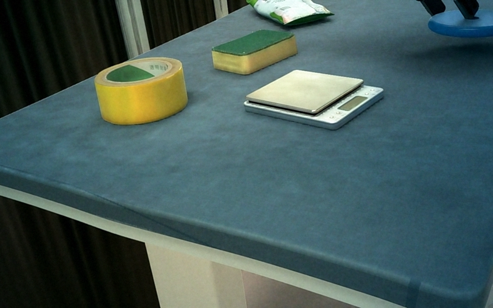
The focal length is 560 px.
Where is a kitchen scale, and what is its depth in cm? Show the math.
Position in the image: (279, 97)
Edges: (255, 91), (367, 107)
Span in the image = √((367 - 255)² + (107 - 91)²) = 113 px
Actual span ≈ 12.9 cm
Depth = focal length · actual span / span in the image = 560 · 12.9 / 113 = 63.9 cm
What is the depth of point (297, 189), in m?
0.464
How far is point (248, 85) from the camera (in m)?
0.707
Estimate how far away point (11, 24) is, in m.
0.804
